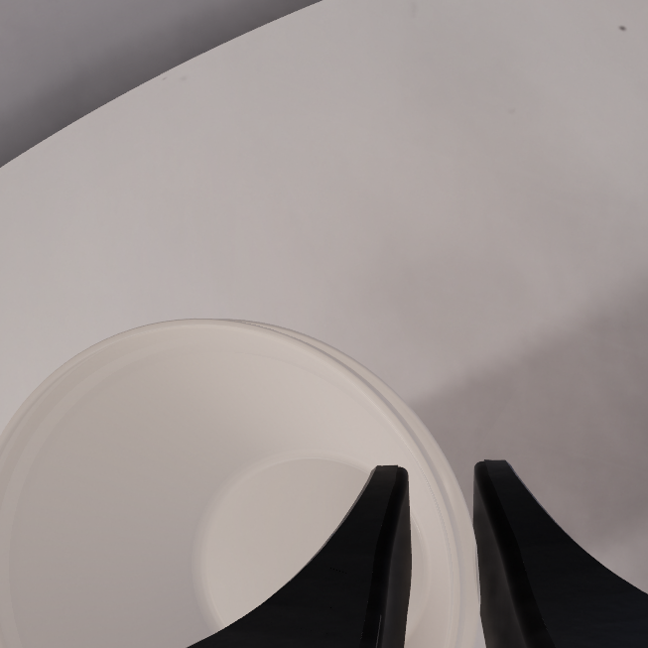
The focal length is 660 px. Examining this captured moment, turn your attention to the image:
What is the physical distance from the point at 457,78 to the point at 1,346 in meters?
0.287

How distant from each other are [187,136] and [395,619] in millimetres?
313

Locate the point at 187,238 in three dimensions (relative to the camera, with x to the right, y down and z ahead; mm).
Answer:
(-71, -43, 331)

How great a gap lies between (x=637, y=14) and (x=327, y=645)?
40.9 centimetres

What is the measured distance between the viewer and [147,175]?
1.145ft

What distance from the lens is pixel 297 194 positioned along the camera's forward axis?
33.0cm

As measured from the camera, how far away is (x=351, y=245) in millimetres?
316

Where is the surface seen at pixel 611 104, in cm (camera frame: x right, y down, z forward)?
(15.5, -12.3, 32.4)

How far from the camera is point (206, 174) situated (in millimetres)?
343

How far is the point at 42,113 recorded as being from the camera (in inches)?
16.43

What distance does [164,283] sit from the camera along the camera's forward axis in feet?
1.066

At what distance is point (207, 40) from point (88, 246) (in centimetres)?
18.4

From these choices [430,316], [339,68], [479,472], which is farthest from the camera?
[339,68]

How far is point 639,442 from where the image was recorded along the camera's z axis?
0.264 meters

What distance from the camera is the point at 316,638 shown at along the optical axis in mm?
66

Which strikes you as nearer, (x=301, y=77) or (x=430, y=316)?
(x=430, y=316)

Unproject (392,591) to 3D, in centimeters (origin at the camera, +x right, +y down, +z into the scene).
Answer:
(0.9, 3.8, 8.9)

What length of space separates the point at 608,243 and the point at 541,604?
26.5 cm

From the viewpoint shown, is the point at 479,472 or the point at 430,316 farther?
the point at 430,316

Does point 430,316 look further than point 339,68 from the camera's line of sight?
No

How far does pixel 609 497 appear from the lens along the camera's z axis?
25.9cm

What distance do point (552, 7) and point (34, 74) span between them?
331 mm

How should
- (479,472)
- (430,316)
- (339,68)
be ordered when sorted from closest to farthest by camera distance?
(479,472)
(430,316)
(339,68)
